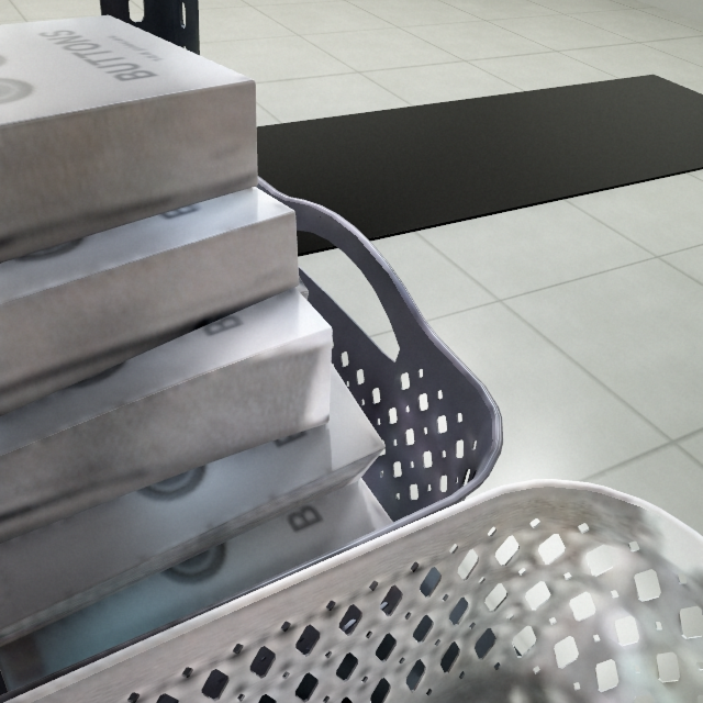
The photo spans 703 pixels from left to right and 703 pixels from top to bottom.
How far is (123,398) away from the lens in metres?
0.18

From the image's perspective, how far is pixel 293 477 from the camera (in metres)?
0.21

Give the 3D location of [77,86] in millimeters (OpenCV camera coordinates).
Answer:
(-64, -61, 181)

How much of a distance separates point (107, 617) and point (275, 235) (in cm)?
10.4

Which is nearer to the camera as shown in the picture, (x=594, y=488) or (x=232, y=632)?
(x=232, y=632)

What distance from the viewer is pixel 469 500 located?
200mm

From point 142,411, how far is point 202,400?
15mm

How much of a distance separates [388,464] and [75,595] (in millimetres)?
141

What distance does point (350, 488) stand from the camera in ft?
0.78

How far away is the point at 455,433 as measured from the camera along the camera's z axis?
254mm

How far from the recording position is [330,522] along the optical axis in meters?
0.23

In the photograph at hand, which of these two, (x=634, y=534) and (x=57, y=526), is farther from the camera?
(x=634, y=534)

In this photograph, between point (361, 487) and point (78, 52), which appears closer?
point (78, 52)

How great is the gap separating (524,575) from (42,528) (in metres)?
0.13

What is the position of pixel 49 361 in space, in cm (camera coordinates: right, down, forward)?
(-6.6, 0.2, 17.2)

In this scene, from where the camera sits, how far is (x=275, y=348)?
19.2 centimetres

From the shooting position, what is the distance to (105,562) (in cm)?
18.2

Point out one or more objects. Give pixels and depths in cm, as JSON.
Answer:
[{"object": "button box", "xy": [327, 456], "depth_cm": 21.6}, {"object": "white basket", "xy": [256, 620], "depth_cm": 17.6}]
